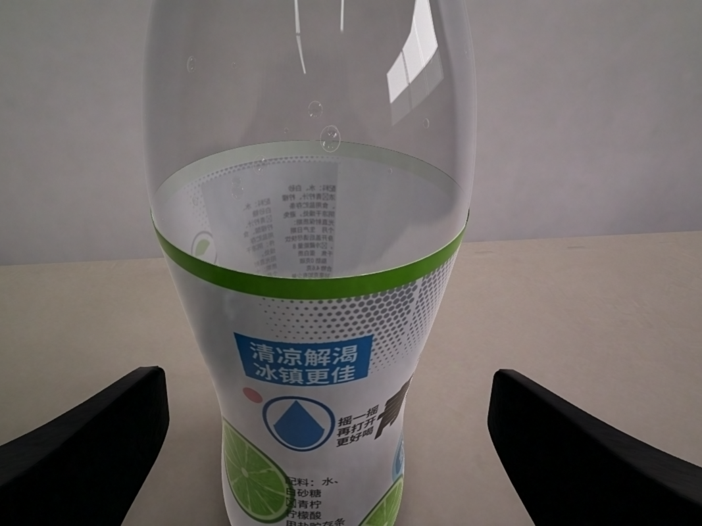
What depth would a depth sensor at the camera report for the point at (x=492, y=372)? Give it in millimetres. 230
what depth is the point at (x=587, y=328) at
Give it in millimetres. 264
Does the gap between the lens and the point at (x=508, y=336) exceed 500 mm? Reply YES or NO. NO
